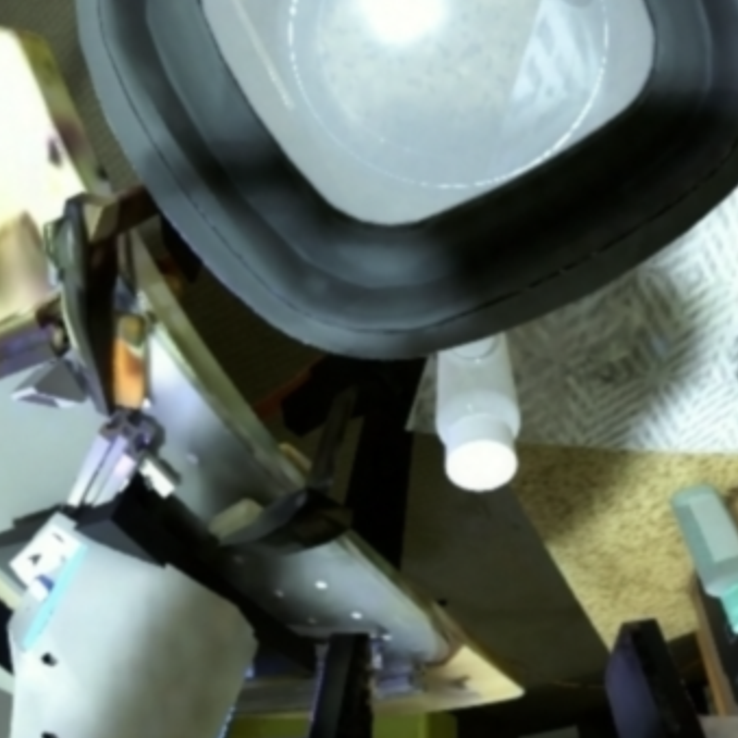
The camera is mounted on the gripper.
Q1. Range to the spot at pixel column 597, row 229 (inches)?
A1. Roughly 4.5 inches.

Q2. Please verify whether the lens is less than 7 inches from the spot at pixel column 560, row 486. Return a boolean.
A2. False

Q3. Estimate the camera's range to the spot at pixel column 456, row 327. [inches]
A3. Roughly 5.2 inches.

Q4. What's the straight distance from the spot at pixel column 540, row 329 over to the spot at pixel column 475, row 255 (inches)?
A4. Roughly 4.8 inches.

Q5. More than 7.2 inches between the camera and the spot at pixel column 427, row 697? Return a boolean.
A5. True

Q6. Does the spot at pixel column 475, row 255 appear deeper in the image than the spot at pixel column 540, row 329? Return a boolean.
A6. False

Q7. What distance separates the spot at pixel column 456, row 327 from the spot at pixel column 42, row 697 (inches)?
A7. Roughly 11.0 inches.

